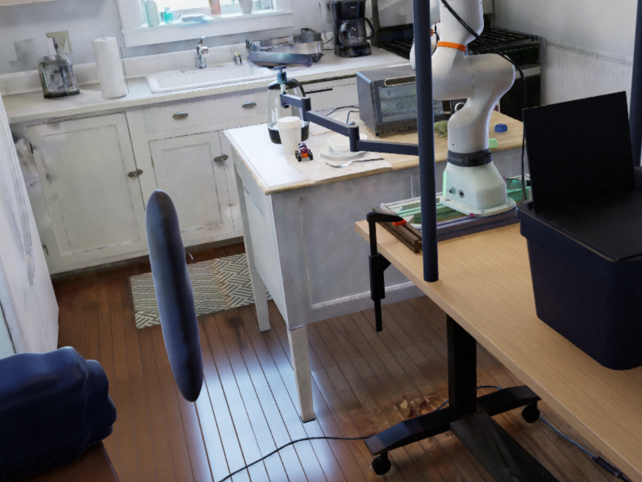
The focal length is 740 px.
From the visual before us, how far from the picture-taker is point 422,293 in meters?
2.618

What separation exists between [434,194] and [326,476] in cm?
118.8

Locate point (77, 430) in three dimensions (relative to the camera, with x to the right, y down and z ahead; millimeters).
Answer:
(-598, 466, 1871)

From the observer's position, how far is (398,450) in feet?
8.167

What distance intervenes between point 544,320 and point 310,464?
48.81 inches

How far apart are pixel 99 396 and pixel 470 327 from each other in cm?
97.0

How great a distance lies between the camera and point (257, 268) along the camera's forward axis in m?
2.935

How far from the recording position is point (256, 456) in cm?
253.8

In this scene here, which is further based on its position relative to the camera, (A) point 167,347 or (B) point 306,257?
(B) point 306,257

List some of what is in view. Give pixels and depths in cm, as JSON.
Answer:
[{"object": "coffee carafe", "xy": [355, 29], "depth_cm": 415.0}, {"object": "coffee maker", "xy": [343, 4], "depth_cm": 411.2}, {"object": "paper towel roll", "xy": [110, 60], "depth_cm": 363.1}]

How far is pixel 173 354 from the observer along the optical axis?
2034 millimetres

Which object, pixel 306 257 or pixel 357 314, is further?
pixel 357 314

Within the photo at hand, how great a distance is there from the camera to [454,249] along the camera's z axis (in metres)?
1.863

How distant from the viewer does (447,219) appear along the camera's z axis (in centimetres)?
204.7

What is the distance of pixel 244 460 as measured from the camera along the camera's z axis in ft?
8.288

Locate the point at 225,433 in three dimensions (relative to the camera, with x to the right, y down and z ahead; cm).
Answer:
(-33.8, 68.3, 266.7)

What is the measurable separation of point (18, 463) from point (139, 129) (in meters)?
2.225

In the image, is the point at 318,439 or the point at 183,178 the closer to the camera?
the point at 318,439
